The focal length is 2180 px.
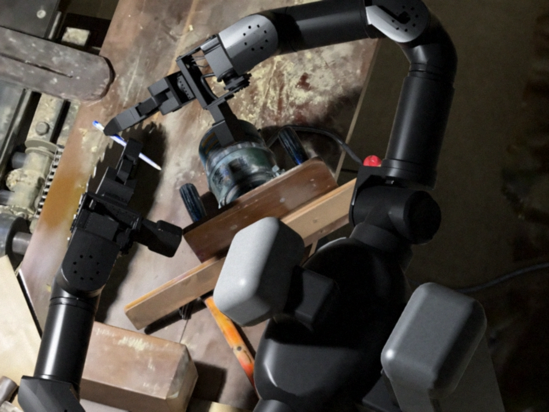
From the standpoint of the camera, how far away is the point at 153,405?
377.0cm

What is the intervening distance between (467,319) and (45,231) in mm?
1157

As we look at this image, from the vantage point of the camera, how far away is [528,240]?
4814 millimetres

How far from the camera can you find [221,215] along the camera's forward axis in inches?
148.37

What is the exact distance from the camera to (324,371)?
10.808ft

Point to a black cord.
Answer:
(338, 138)

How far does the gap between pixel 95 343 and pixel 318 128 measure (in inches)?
23.31

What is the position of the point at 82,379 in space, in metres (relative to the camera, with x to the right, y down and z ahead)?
(-0.332, 0.300, 3.770)

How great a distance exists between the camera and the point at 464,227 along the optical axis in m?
4.853

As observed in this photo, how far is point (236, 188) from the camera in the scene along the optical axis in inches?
151.27

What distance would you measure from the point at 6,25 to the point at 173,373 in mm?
909

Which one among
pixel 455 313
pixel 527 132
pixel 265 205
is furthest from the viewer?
pixel 527 132

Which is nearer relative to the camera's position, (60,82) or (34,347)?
(34,347)

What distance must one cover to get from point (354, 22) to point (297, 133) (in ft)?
1.808

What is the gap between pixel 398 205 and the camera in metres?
3.406

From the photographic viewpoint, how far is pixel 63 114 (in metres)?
4.266

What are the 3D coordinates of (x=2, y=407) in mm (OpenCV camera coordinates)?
(-479, 356, 3839)

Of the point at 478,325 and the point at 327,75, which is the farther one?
the point at 327,75
